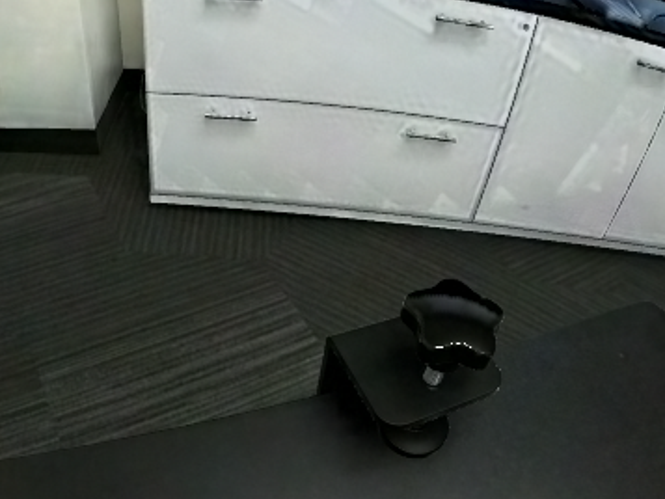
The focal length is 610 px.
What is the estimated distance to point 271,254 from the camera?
161.1cm

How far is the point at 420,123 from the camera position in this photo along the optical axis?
1.55m

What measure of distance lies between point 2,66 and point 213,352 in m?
1.07

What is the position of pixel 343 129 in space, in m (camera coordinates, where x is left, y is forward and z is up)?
(-0.034, 1.552, 0.305)

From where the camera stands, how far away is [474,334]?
0.873 ft

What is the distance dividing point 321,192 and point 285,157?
0.500 feet

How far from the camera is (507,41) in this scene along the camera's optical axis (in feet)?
4.57

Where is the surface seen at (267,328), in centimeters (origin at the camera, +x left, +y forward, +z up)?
(15.2, 142.9, -18.6)

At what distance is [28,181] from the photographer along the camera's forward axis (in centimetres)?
169.4

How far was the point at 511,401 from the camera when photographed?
1.171ft

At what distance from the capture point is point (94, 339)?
132.0 centimetres

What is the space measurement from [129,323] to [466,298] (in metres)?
1.23

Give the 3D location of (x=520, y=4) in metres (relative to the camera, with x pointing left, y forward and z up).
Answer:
(-0.460, 1.323, 0.564)

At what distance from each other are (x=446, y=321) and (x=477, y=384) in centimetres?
5.9

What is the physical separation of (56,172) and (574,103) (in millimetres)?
1513

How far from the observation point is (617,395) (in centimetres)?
37.2

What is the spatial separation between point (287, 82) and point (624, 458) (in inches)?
49.80

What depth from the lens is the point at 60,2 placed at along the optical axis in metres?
1.46
